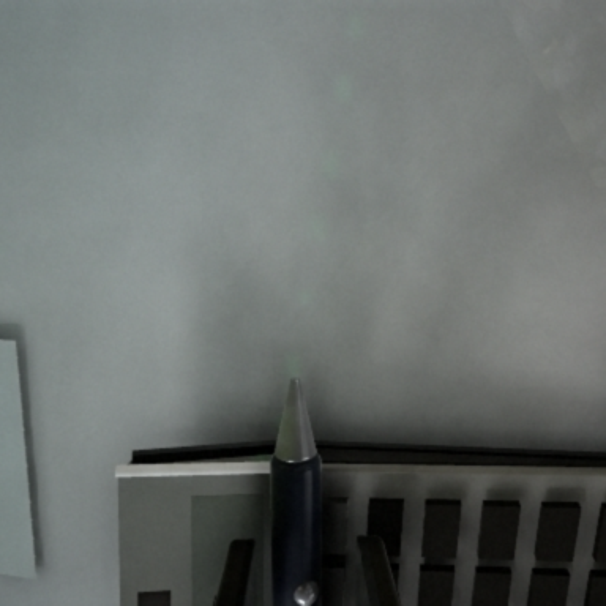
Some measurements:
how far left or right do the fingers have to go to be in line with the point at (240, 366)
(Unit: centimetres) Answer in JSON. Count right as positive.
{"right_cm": -1.8}
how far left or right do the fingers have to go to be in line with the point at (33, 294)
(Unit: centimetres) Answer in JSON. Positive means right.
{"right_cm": -8.0}
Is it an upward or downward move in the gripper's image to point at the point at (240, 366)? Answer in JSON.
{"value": "up"}
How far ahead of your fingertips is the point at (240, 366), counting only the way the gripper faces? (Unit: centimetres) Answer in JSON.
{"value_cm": 2.2}
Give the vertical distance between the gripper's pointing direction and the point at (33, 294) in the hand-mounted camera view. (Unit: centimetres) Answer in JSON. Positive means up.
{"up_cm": 6.7}
